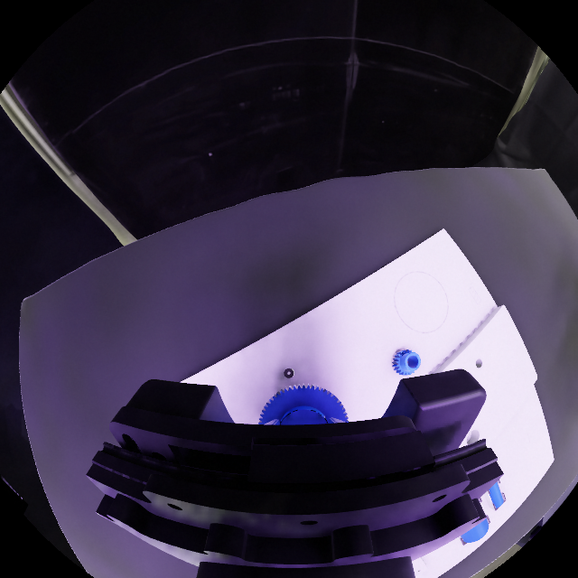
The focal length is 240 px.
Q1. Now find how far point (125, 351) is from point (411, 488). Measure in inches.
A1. 10.7

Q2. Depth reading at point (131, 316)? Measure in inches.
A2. 8.8

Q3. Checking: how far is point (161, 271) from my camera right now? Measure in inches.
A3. 9.3

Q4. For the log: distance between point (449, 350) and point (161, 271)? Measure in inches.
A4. 12.1

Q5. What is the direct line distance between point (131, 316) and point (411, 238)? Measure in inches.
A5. 12.6

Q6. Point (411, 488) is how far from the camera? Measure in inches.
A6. 0.9

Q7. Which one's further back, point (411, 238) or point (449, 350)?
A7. point (411, 238)

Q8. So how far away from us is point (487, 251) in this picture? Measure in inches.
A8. 9.1

